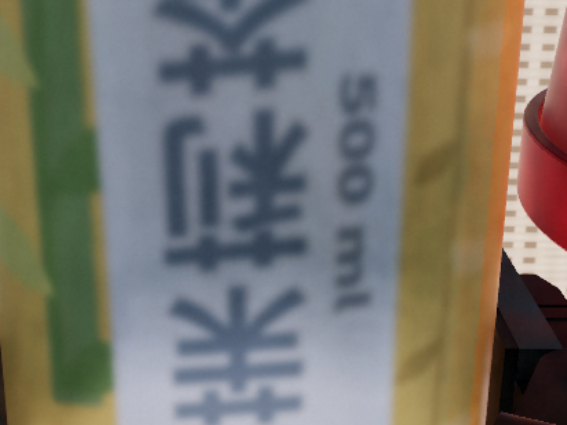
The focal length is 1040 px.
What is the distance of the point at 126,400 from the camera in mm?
115

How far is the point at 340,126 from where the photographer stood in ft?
0.34

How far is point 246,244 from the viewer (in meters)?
0.11

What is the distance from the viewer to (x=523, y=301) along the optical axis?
13.1cm

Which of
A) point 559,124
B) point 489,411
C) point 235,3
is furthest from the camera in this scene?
point 559,124

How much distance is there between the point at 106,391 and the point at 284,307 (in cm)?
2.2

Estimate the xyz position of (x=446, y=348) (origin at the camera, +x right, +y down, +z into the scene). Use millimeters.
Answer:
(18, 15, 115)

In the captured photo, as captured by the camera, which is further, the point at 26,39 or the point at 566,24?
the point at 566,24

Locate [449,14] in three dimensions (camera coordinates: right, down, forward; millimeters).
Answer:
(16, -19, 102)

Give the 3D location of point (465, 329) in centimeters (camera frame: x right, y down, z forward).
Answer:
(2.0, 1.3, 11.6)

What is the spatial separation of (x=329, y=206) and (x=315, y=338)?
0.60 inches

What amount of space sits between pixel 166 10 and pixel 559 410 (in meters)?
0.06

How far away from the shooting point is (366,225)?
0.11 m

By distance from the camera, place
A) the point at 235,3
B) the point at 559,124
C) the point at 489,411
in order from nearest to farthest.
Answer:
the point at 235,3
the point at 489,411
the point at 559,124

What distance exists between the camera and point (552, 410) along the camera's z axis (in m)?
0.10

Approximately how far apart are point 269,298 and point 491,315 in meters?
0.03

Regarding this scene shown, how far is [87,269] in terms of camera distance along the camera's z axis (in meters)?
0.11

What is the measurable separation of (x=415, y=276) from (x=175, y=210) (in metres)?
0.03

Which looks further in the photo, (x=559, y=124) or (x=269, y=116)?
(x=559, y=124)

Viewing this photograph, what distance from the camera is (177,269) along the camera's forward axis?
110 millimetres

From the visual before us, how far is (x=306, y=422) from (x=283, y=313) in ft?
0.04

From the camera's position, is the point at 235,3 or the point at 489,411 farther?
the point at 489,411

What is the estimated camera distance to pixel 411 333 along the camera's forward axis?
0.11 metres
